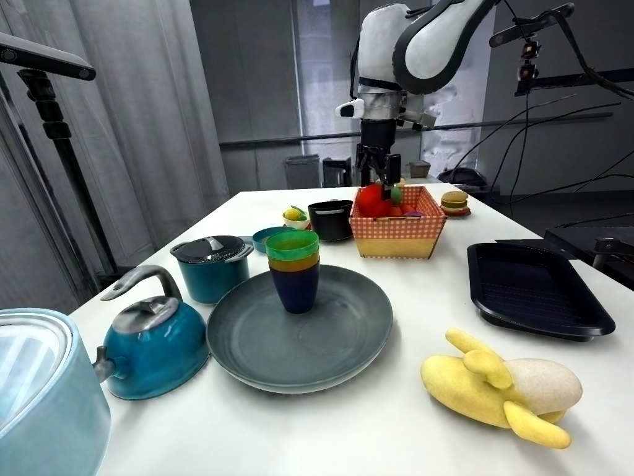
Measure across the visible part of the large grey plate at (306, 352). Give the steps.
Real size ~ 24.3 cm
Edge pixels: (206, 341), (393, 318)
Size in the image = sqrt((393 - 206)**2 + (341 - 318)**2) = 188 px
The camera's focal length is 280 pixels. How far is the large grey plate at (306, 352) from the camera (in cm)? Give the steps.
Depth = focal length * real size / size in the image = 280 * 24.3 / 188 = 36.2 cm
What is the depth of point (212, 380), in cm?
32.9
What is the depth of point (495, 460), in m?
0.24
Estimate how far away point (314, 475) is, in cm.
23.5
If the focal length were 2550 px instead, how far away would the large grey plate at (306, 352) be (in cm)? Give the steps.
Depth = focal length * real size / size in the image = 2550 * 24.3 / 188 = 329.6 cm
